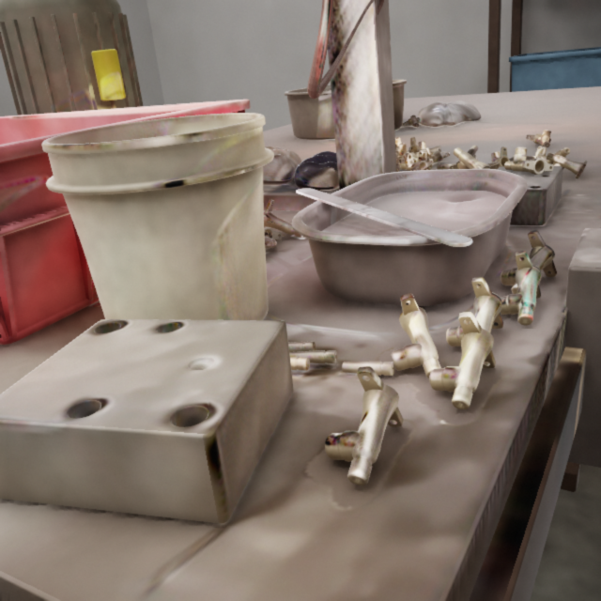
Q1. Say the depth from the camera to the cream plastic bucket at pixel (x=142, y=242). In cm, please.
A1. 32

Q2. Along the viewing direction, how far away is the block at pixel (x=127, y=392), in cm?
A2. 23

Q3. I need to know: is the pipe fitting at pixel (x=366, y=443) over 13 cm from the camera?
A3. yes

